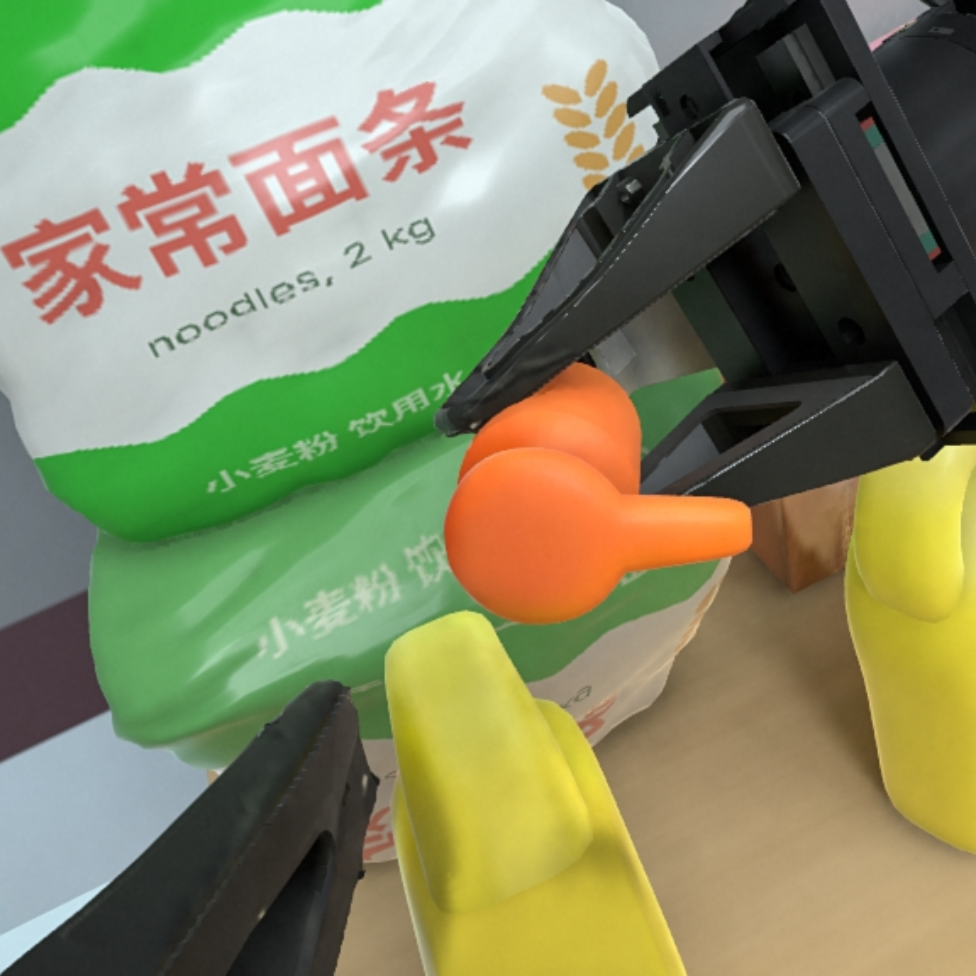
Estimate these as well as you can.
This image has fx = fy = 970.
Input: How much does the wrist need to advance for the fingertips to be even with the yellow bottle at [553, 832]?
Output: Approximately 65 mm.
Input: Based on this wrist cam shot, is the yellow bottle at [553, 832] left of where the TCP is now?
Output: Yes.
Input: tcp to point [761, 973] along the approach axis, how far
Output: Approximately 121 mm.
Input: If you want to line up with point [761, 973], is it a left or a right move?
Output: Right.
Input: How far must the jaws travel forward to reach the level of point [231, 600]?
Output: Approximately 169 mm.
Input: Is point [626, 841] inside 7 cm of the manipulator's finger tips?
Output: No.
